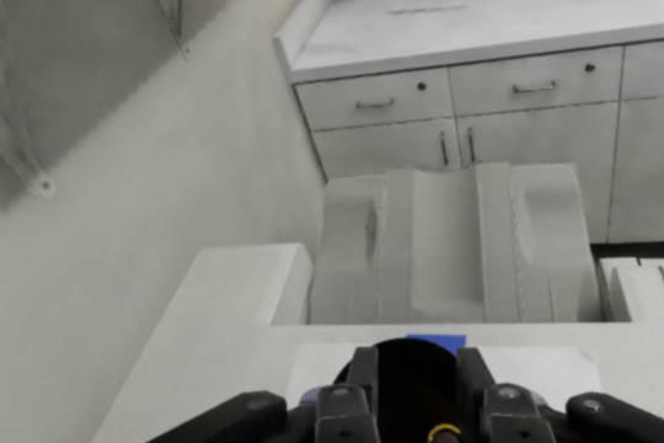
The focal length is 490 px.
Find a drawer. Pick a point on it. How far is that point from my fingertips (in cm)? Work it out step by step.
Where the fingertips would meet: at (416, 378), depth ~ 16.4 cm
Drawer: at (537, 78), depth ~ 132.0 cm
Ahead = object depth - fingertip depth = 132.0 - 16.4 = 115.6 cm
Right of the fingertips ~ 38.1 cm
Down from the fingertips ~ -28.7 cm
Total distance = sqrt(ahead**2 + right**2 + down**2) = sqrt(115.6**2 + 38.1**2 + (-28.7)**2) = 125.1 cm
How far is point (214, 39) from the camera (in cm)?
106.7
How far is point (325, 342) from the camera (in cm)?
49.4
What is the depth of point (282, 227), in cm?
131.3
